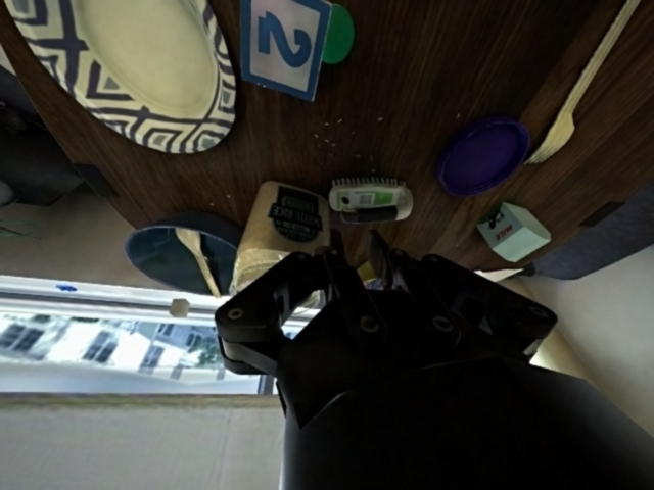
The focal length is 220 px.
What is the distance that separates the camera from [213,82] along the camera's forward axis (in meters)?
0.202

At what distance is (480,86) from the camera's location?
0.701 feet

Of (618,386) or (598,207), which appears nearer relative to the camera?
(598,207)

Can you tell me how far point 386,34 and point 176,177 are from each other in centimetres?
28.5

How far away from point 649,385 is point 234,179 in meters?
1.813

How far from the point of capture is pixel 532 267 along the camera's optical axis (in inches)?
38.89

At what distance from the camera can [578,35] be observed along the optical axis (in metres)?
0.187

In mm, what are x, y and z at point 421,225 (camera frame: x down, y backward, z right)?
(-33, -356, 157)

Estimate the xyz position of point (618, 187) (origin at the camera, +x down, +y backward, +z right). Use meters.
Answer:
(-0.082, -0.306, 0.415)

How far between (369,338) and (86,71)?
305mm

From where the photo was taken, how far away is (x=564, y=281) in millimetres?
1275

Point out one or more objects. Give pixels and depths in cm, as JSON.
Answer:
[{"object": "white toy block", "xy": [268, 42], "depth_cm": 7.7}, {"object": "beige spoon", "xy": [191, 244], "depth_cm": 33.9}, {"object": "purple lid", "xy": [478, 157], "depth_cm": 26.6}, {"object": "beige utensil", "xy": [549, 148], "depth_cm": 24.8}]

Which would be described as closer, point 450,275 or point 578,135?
point 450,275

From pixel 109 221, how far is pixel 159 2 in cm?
124.3

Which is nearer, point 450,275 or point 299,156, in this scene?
point 450,275

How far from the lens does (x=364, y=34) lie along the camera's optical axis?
0.185 metres

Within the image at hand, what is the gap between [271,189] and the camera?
269 mm

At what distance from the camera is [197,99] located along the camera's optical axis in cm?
21.6
